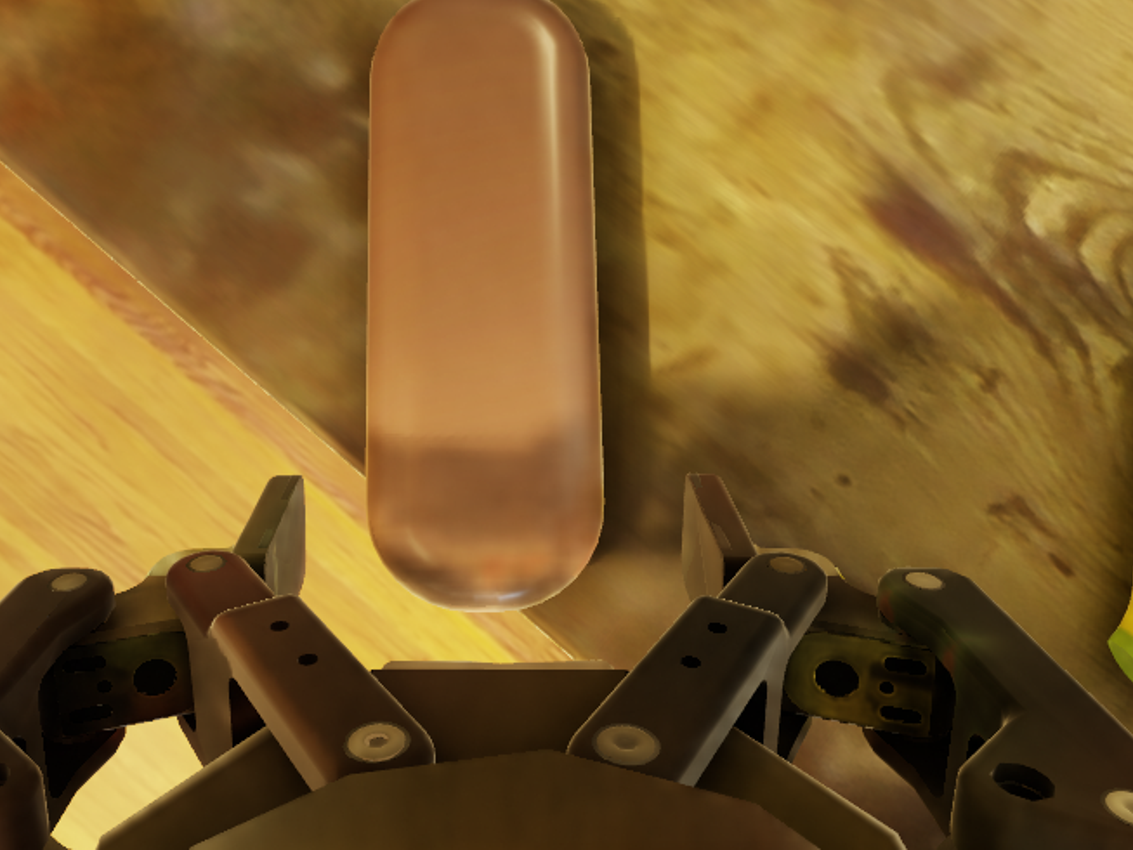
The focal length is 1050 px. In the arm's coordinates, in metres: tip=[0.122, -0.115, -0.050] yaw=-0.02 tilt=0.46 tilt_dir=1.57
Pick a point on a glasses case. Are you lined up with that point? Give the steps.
Glasses case: at (490, 261)
Going straight down, the gripper lands at: (490, 512)
Gap right in the picture ≈ 0.000 m
Gap up in the picture ≈ 0.051 m
Picture right, in the arm's axes = (cos(yaw), sin(yaw)) = (cos(-0.02), sin(-0.02)) = (1.000, -0.020)
Picture up, in the arm's axes = (-sin(yaw), cos(yaw)) = (0.020, 1.000)
Move = gap right × picture right + gap up × picture up = 0.000 × (1.000, -0.020) + 0.051 × (0.020, 1.000) = (0.001, 0.051) m
New position = tip + move = (0.122, -0.115) + (0.001, 0.051) = (0.123, -0.064) m
Length of the move = √(0.001² + 0.051²) = 0.051 m
Lined up (within 0.02 m)? 0.051 ≥ 0.02, so no
